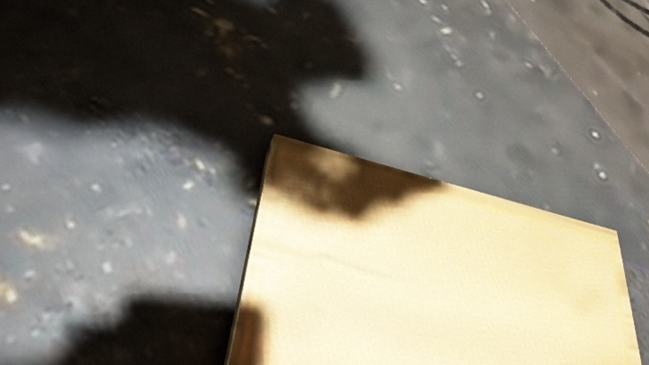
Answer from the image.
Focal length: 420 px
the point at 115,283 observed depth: 14.4 centimeters
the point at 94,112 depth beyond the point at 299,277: 2.2 centimeters
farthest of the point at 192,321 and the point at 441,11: the point at 441,11
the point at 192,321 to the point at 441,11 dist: 22.8 centimeters
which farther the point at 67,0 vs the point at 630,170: the point at 630,170
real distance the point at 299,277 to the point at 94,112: 10.6 centimeters
